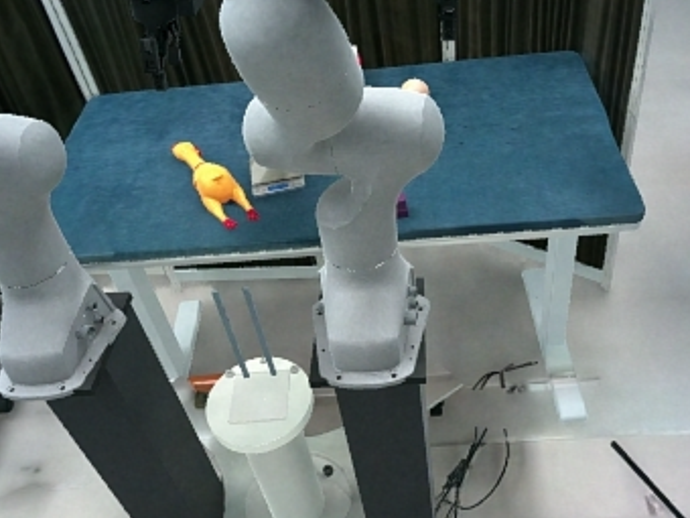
Please estimate how far pixel 542,259 lies from the yellow rubber chicken at 212,181.
A) 228 centimetres B) 448 centimetres C) 116 centimetres
C) 116 centimetres
How far back from the lens is pixel 114,200?
A) 143 centimetres B) 95 centimetres
A) 143 centimetres
Seen from the camera, which is farther off, pixel 542,259 or the yellow rubber chicken at 212,181?
A) the yellow rubber chicken at 212,181 B) pixel 542,259
B) pixel 542,259
the depth at pixel 51,285?
A) 175 centimetres B) 106 centimetres
B) 106 centimetres
Need to know the nearer one: pixel 37,157 or pixel 609,137.
A) pixel 609,137 B) pixel 37,157
B) pixel 37,157
How far does the camera sit from pixel 406,311?
A) 101 centimetres B) 185 centimetres
A) 101 centimetres
Depth reading at pixel 94,185?
A) 255 centimetres B) 86 centimetres C) 148 centimetres
C) 148 centimetres
